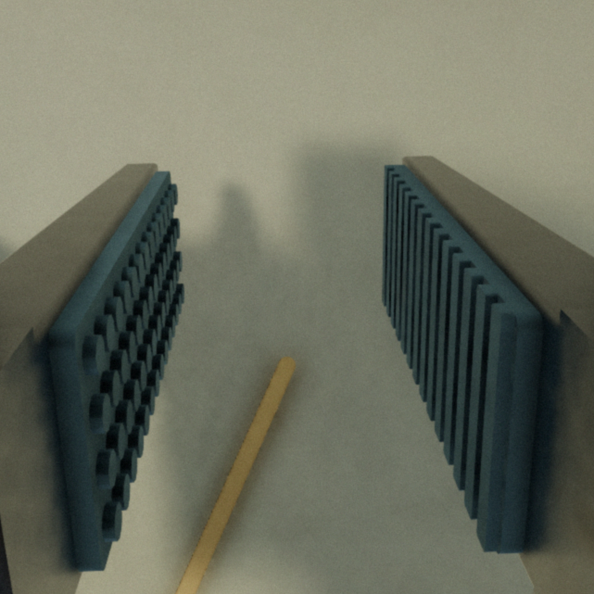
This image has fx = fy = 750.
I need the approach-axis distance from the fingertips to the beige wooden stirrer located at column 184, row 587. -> around 5.0 centimetres
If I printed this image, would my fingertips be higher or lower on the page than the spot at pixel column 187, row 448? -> higher
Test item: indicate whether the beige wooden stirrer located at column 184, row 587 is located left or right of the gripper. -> left
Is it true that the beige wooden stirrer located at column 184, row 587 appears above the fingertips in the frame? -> no
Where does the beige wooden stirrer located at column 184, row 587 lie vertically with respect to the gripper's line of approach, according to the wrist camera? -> 10.9 centimetres down
